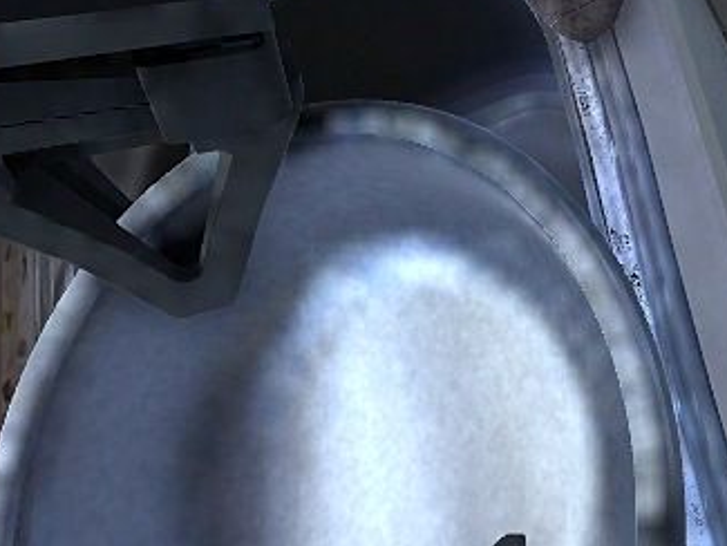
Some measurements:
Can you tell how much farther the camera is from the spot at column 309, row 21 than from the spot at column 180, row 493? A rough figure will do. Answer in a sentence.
It's 0.23 meters farther away.
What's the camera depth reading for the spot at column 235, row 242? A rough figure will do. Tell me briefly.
About 0.19 meters from the camera.
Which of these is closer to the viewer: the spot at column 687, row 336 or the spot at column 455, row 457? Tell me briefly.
The spot at column 455, row 457, I think.
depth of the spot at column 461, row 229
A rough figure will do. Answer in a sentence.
Its depth is about 0.18 meters.
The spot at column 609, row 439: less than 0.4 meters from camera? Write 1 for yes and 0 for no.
1
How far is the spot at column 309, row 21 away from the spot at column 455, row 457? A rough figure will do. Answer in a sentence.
I'd say 0.33 meters.
